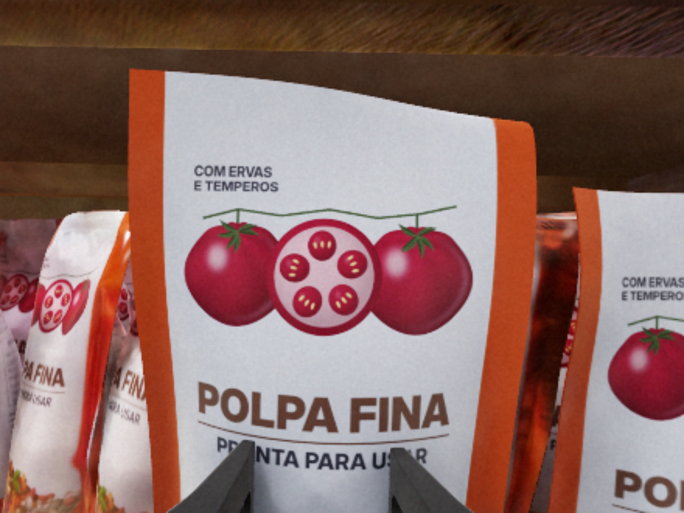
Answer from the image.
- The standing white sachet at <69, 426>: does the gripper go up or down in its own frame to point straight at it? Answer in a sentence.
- In gripper coordinates, the vertical direction toward the standing white sachet at <69, 426> is down.
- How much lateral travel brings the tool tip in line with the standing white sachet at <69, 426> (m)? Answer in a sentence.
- The lateral shift required before the jaws line up with the standing white sachet at <69, 426> is 0.122 meters left.
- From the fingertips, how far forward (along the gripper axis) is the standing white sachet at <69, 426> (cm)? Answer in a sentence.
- Along the tool axis, the standing white sachet at <69, 426> sits beyond the tool tip by 5.9 centimeters.
